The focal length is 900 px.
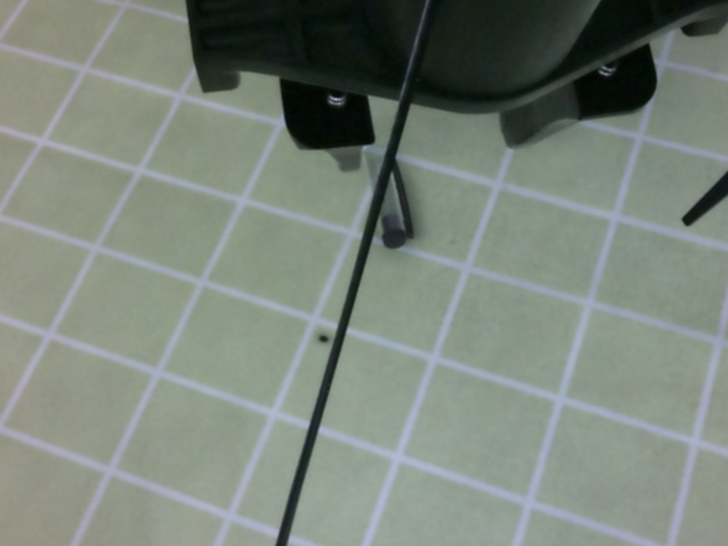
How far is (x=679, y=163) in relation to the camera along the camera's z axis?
361 millimetres

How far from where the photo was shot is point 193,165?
376 mm

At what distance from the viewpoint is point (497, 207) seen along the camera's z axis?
0.357 m

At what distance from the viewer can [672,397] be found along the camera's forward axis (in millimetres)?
318

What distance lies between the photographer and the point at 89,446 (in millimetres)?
324

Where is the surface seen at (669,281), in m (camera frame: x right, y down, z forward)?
(0.114, 0.003, 0.338)

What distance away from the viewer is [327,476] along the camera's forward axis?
1.029ft

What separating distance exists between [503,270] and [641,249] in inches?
2.09

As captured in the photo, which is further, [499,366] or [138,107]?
[138,107]

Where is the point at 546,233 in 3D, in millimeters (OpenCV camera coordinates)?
(70, -15, 351)

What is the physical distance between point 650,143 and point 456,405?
0.136 meters

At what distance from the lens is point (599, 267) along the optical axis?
342mm

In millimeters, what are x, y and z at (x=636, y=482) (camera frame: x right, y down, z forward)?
(93, 71, 306)

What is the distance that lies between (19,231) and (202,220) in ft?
0.247

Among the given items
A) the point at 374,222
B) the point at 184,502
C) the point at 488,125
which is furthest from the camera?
the point at 488,125

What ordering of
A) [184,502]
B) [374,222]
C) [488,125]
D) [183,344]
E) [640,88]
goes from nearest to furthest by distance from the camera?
[374,222] → [640,88] → [184,502] → [183,344] → [488,125]

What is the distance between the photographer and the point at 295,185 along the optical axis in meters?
0.368

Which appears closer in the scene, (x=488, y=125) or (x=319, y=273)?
(x=319, y=273)

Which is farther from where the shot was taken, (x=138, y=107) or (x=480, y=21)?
(x=138, y=107)

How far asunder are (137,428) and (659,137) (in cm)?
23.4

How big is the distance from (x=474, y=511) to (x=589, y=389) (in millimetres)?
60

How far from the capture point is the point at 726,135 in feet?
1.199

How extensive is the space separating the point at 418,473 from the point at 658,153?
162mm
